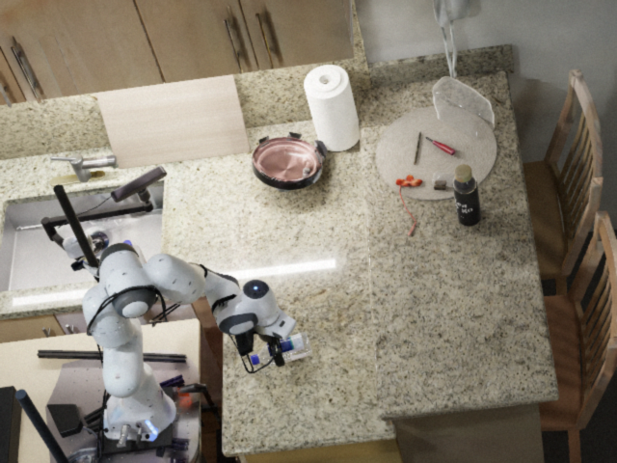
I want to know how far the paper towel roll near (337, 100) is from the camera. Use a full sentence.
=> The estimated depth of the paper towel roll near (337, 100) from the camera is 4.53 metres.
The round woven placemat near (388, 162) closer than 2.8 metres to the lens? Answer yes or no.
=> No
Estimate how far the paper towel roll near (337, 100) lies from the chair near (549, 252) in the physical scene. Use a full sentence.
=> The segment joining the chair near (549, 252) and the paper towel roll near (337, 100) has a length of 0.84 metres.
